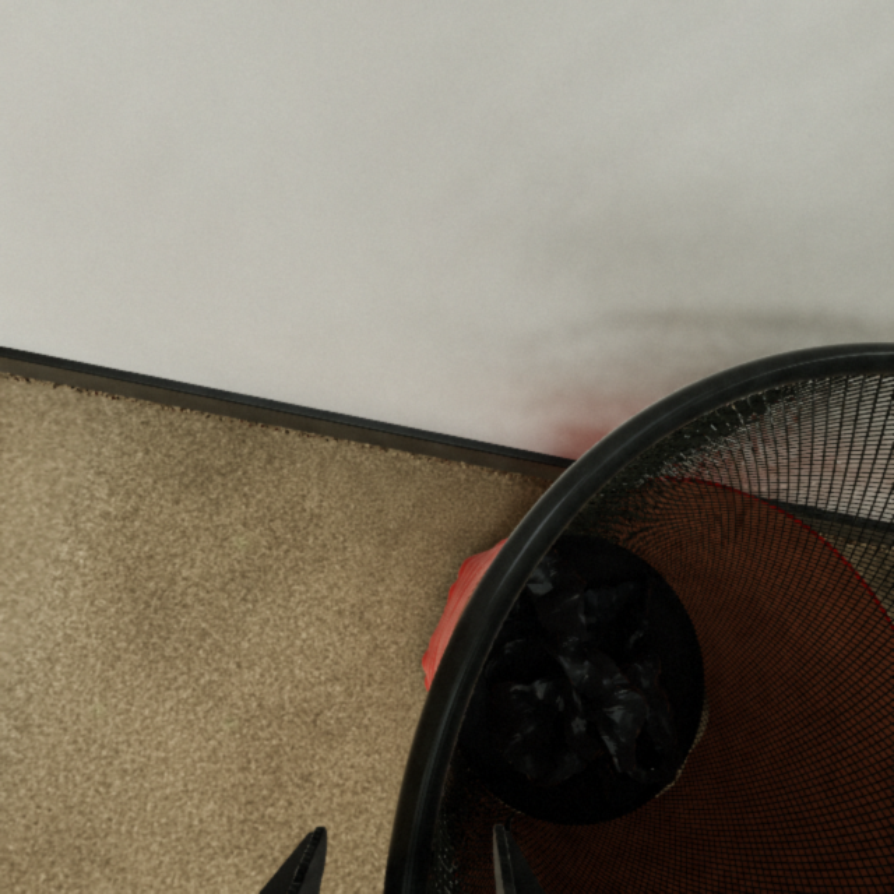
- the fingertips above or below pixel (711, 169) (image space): below
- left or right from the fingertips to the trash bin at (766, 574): right
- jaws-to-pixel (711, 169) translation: right by 7 centimeters, up by 15 centimeters, forward by 1 centimeter
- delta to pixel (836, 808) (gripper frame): right by 19 centimeters, down by 9 centimeters, forward by 13 centimeters
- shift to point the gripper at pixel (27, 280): left by 17 centimeters, up by 15 centimeters
